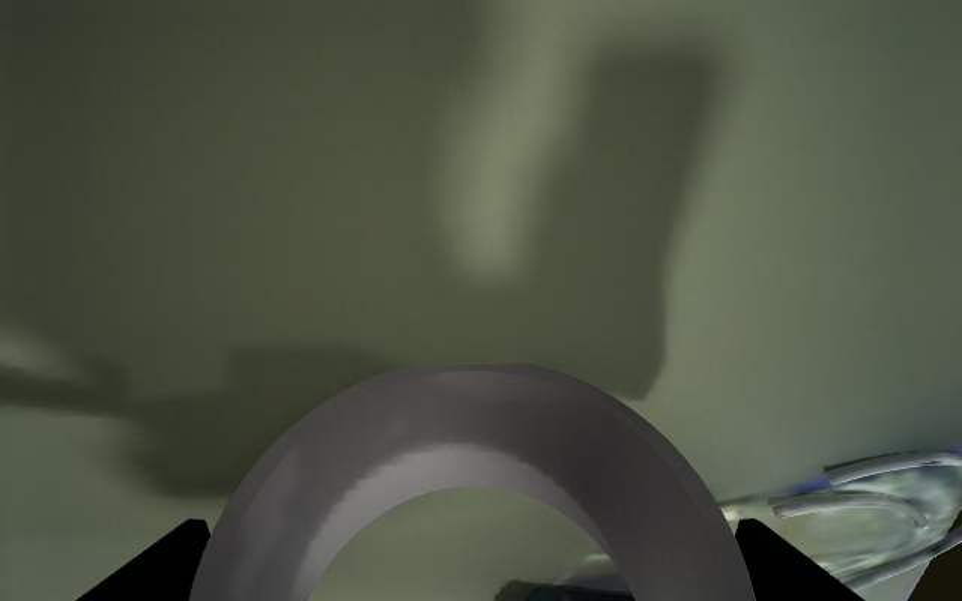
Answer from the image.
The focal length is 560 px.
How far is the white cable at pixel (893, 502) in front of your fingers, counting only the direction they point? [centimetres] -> approx. 4.4 centimetres
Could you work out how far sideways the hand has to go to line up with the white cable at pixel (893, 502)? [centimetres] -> right 12.2 centimetres
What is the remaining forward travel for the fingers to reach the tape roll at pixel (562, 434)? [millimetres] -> approx. 21 millimetres
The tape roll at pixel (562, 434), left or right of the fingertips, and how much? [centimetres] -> right 1.9 centimetres
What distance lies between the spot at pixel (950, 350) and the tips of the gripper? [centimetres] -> approx. 11.0 centimetres
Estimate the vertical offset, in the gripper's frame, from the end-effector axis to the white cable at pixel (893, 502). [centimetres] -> down 3.8 centimetres
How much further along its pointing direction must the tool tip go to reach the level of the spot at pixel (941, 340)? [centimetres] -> approx. 2.8 centimetres
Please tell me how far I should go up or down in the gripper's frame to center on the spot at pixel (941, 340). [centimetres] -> up 2.8 centimetres
